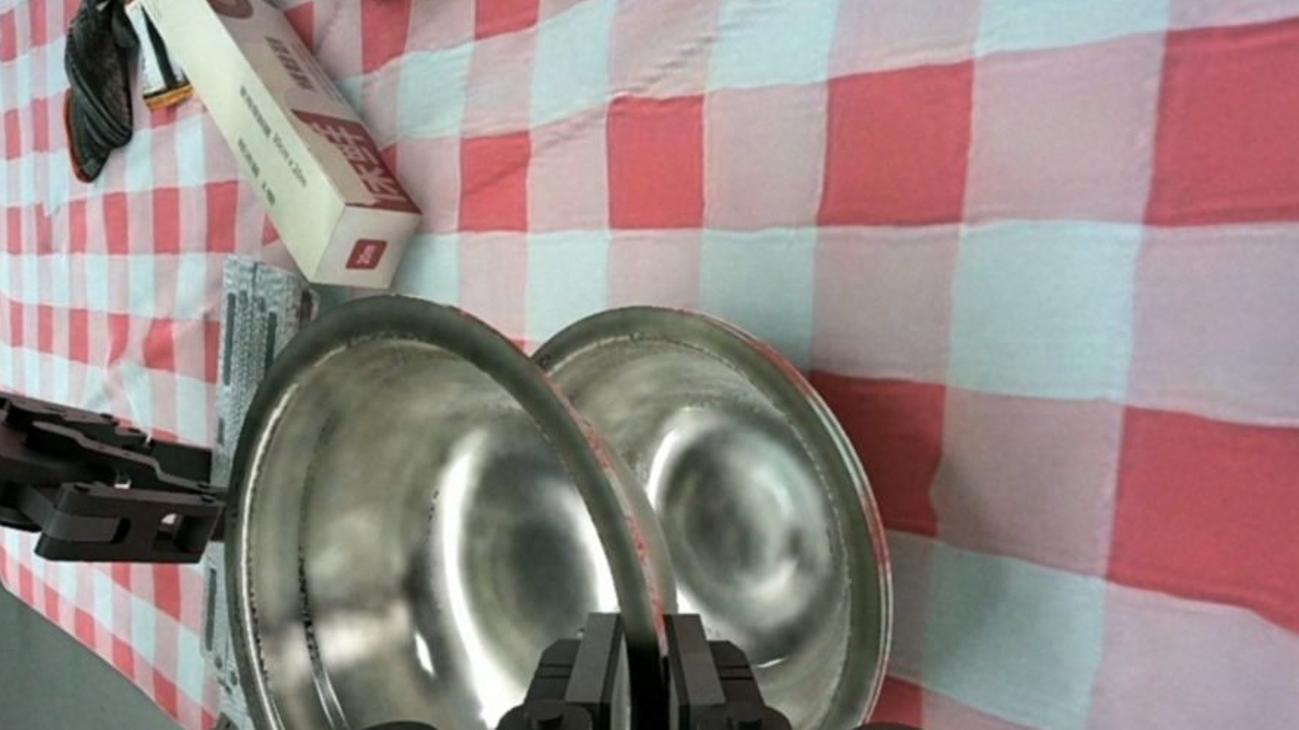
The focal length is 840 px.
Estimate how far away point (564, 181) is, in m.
0.30
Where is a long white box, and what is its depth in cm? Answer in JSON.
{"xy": [305, 190], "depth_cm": 33.7}
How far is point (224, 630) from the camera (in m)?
0.42
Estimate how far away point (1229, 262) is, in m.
0.18
